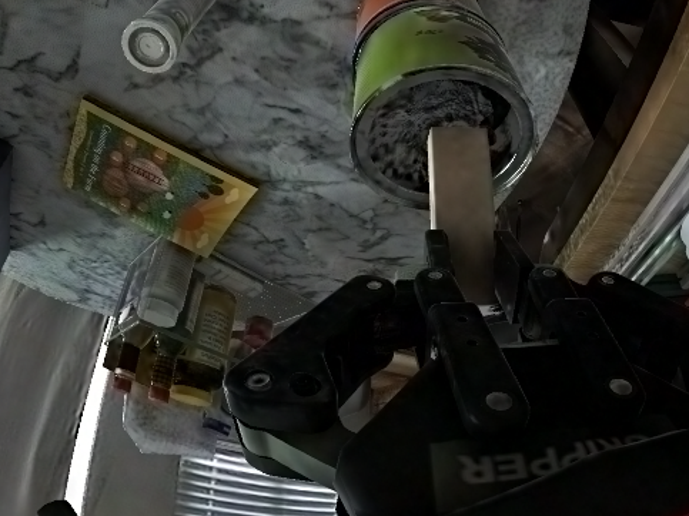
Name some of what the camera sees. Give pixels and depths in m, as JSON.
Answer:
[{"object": "yellow book", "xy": [180, 186], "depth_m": 0.397}, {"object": "clear plastic organizer", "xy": [251, 304], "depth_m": 0.518}, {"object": "small white container", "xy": [170, 10], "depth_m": 0.190}]

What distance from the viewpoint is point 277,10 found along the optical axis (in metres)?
0.252

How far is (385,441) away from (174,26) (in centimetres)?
21.8

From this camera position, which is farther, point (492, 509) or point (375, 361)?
point (375, 361)

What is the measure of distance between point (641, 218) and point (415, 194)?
42.2cm

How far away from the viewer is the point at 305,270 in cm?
53.3

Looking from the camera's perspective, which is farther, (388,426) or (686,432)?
(388,426)

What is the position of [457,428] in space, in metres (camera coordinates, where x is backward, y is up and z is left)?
(-0.072, -0.032, -0.020)

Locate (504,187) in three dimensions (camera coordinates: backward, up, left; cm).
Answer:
(-19.6, 3.4, -7.9)

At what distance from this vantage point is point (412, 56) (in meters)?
0.154

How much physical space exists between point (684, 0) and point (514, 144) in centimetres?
29.8

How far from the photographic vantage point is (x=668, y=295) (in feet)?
1.857

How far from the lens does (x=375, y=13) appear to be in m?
0.198

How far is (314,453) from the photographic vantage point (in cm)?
7.6

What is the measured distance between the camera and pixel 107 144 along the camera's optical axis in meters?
0.353

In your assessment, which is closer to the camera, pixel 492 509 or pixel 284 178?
pixel 492 509

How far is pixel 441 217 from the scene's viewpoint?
0.163m

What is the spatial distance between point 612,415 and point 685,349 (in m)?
0.042
